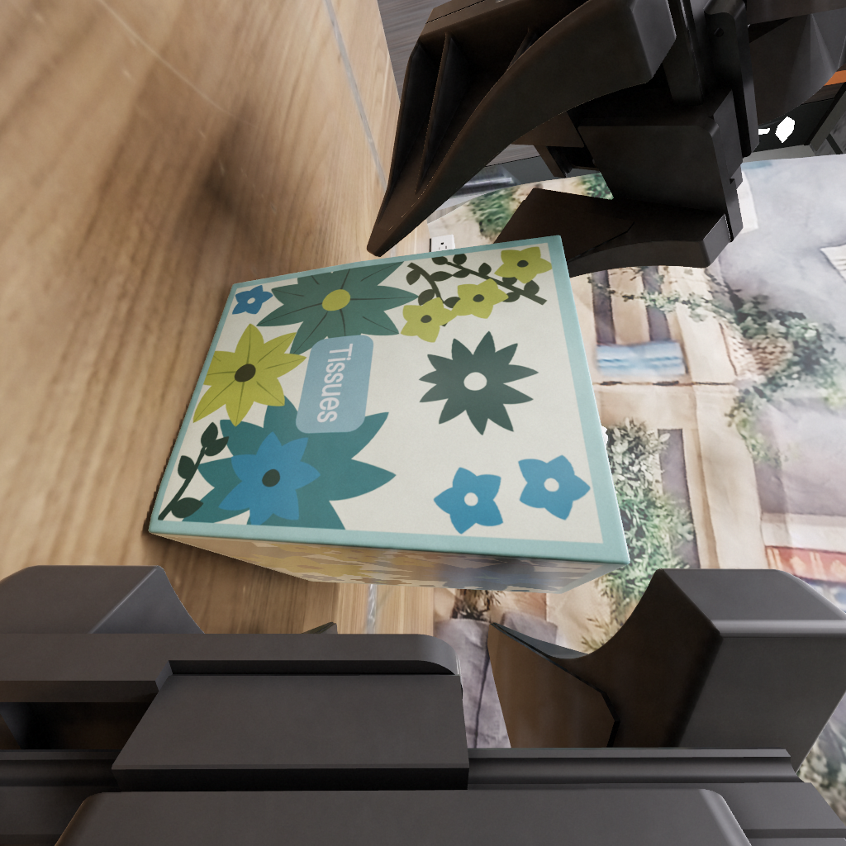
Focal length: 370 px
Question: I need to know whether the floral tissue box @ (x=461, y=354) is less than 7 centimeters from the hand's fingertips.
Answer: No

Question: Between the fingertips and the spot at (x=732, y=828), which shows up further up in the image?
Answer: The fingertips

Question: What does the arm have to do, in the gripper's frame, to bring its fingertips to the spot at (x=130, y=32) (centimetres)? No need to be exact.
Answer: 9 left, 20 up, 5 forward

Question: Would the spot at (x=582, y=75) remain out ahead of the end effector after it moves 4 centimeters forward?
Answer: No

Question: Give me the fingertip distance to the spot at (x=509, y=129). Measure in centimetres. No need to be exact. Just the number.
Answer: 18

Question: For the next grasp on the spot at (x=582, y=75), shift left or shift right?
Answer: right

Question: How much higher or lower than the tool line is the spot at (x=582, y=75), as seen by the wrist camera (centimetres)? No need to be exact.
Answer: 18 up

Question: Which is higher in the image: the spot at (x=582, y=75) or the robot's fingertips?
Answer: The spot at (x=582, y=75)

